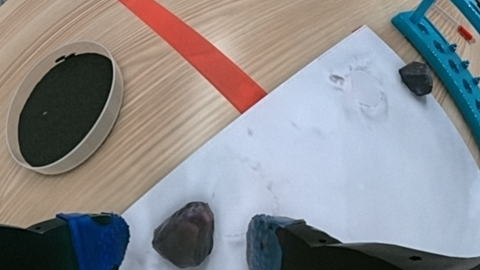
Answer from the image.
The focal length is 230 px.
remaining end effector advance to the dark gray mineral at 415,83, in cm?
Answer:
3.9
What's the camera's distance to the blue tube rack at 465,98, in cm?
Answer:
11.6
What is the fingertip distance to the spot at 395,108, in cm?
Answer:
14.3
lateral delta fingertips to the dark gray mineral at 415,83
Report lengths in cm. Count left as positive.
Answer:
-14.8
Sideways and up-down adjustment to point the claw at the blue tube rack at 465,98, in cm? Positive means left and down.
Answer:
(-21.7, -7.7)
What's the hand-relative offset to the spot at 229,130, in cm? Count left and down and forward as positive.
Answer:
(-1.8, -3.8, 3.0)
What distance along the pointing axis separates the jaws from the spot at 237,115, in cm?
Answer:
3.6
